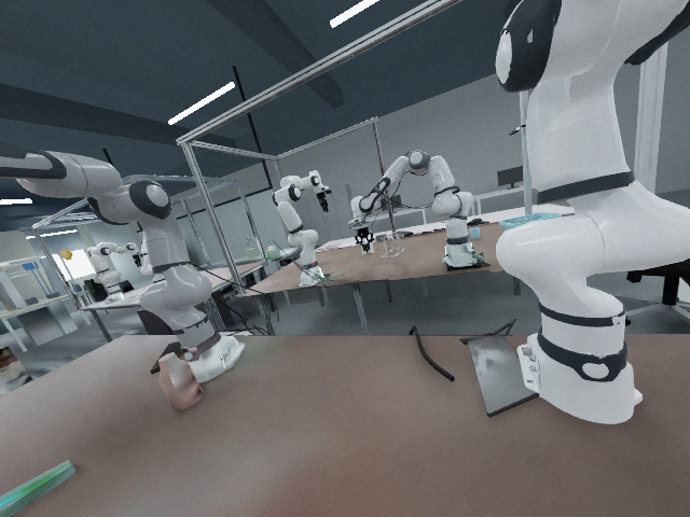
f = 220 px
The real-world distance between the point at column 480, row 248 and the point at column 183, row 137 is approximately 2.21 meters.
The z-distance from the camera to the pink bottle at column 183, row 397 is 0.69 meters.
From the viewpoint of this photo, the point at column 294, row 81 is 1.18 meters away.
